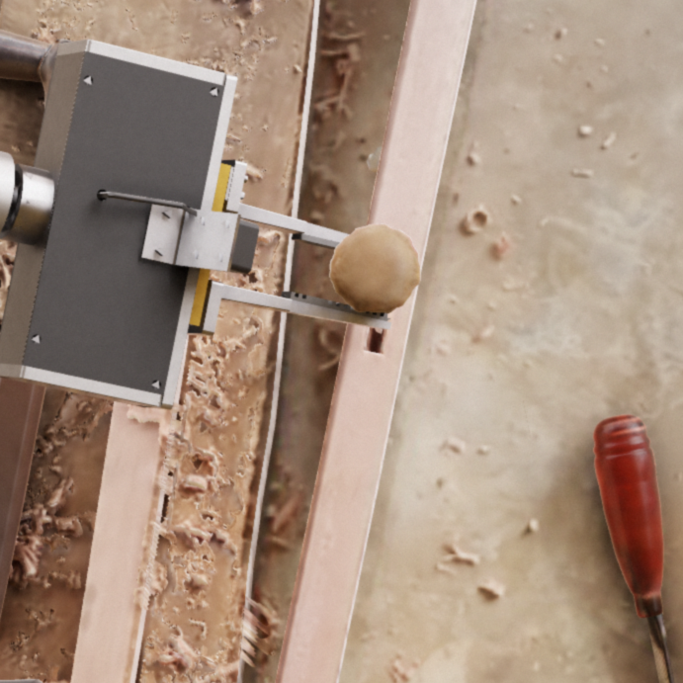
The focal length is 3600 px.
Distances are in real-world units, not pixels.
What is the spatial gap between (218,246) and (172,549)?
252mm

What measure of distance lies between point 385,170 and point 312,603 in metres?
0.232

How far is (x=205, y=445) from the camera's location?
6.114 ft

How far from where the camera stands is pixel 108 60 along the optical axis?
65.66 inches

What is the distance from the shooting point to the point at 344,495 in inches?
74.30

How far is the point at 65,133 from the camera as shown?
1.665 meters

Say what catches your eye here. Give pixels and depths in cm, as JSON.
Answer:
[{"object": "chisel", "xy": [379, 264], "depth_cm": 165.7}]

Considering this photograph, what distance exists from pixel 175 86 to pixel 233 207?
0.064m

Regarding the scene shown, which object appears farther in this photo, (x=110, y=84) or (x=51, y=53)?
(x=51, y=53)

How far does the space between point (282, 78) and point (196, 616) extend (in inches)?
11.16

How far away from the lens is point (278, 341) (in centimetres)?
187.4

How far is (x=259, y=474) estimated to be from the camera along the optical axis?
73.64 inches

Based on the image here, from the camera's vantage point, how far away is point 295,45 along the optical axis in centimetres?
187.8

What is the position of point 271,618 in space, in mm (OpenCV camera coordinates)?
(-38, 150, 1951)

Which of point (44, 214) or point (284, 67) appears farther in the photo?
point (284, 67)

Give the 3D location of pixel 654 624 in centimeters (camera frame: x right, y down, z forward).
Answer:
(16.8, 15.2, 193.7)

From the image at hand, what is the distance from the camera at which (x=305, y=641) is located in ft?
6.163
